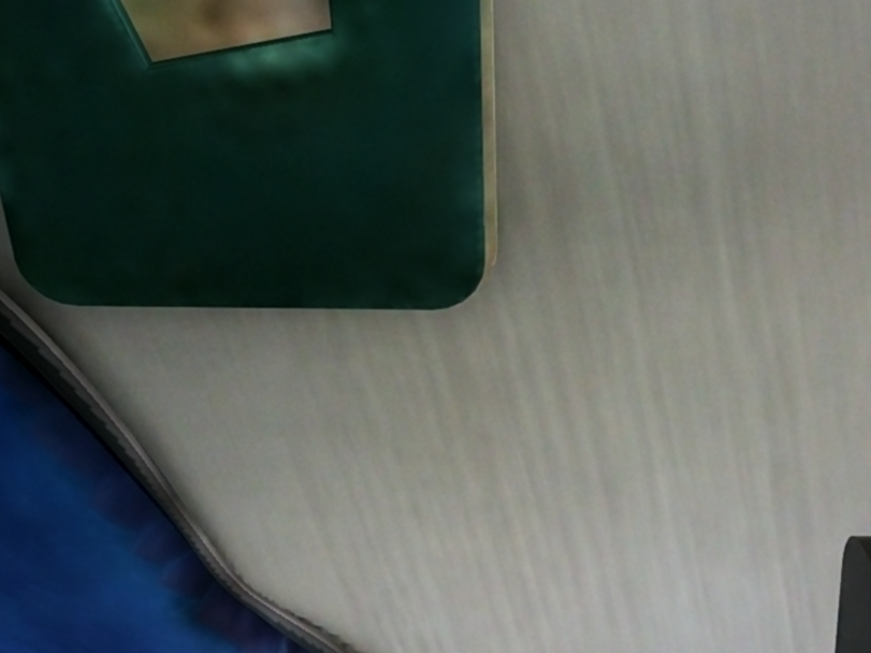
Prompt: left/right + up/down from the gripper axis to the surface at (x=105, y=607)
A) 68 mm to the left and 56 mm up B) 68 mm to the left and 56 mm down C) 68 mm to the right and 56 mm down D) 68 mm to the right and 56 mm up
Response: B

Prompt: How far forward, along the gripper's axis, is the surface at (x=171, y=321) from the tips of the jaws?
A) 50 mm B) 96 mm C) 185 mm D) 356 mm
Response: B

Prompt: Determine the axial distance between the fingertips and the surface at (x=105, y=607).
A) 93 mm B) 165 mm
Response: A

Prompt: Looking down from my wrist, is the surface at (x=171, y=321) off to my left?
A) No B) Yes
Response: B

